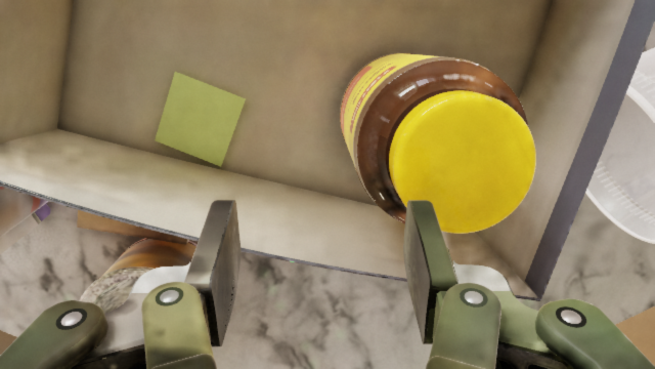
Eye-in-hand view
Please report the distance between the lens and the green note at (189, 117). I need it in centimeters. Approximately 35.1 cm.
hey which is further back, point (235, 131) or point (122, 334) Point (235, 131).
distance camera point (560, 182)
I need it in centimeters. Approximately 27.8 cm.
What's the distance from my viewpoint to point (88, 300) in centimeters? Approximately 32.4 cm.
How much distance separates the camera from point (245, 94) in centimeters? Approximately 35.1 cm.
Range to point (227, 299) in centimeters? Approximately 13.4 cm.
